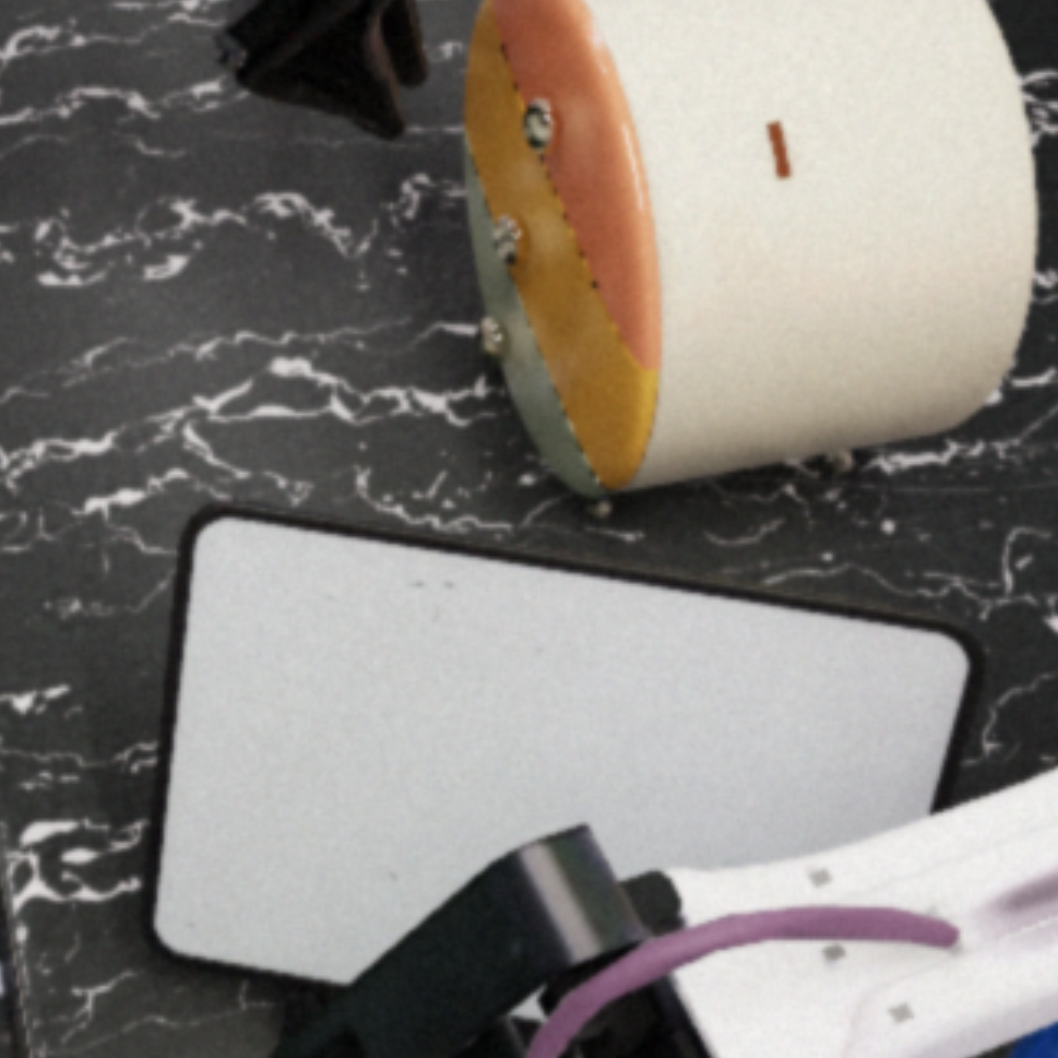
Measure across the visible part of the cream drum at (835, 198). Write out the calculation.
True size ≈ 25.8 cm
Endpoints: (475, 253), (1034, 169)
Apparent size = sqrt((1034 - 475)^2 + (253 - 169)^2) = 565 px
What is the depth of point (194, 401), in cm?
104.9
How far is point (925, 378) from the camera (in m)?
0.881
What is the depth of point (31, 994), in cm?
89.0
